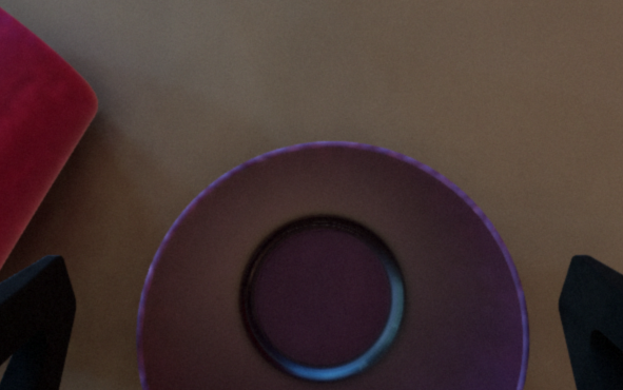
Pixel (19, 250) is less than 10 centimeters from camera, true?
[1] No
[2] Yes
1
Nearer to camera: pixel (597, 276), or pixel (435, 150)?
[1] pixel (597, 276)
[2] pixel (435, 150)
1
From the camera's viewpoint, is pixel (16, 369) closer in than pixel (498, 23)?
[1] Yes
[2] No
1
distance camera pixel (545, 162)
[1] 7.3 centimeters
[2] 12.6 centimeters
[3] 21.5 centimeters
3
From the camera, how far is pixel (150, 176)?
[1] 42.4 centimeters
[2] 21.4 centimeters
2
Measure how far pixel (545, 162) and pixel (597, 276) are from each other.
[1] 10.8 centimeters
[2] 19.9 centimeters
1
